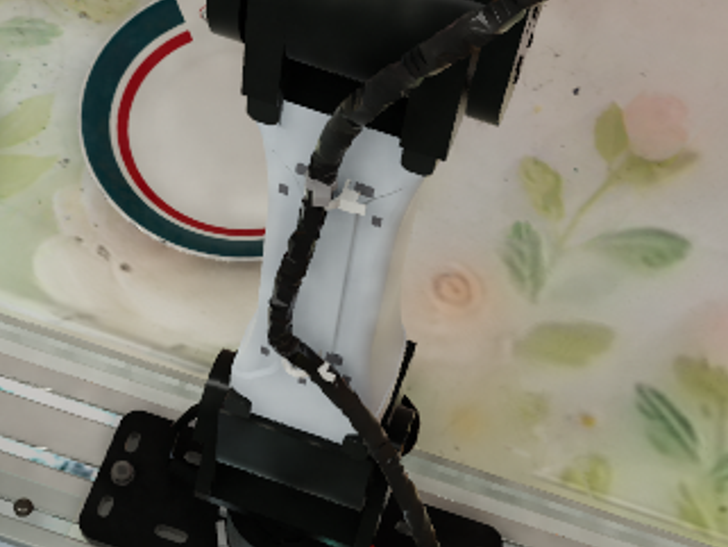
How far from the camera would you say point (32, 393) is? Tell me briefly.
The depth is 31.5 in.

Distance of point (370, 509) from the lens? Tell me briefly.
26.5 in or so.

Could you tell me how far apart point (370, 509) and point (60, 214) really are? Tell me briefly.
10.6 in

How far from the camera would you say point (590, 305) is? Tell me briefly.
Roughly 32.9 in from the viewpoint.

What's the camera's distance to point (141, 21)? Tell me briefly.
It's 34.4 in away.

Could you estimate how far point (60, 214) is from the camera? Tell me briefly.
About 33.0 in from the camera.

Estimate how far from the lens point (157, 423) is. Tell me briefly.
Roughly 30.8 in.

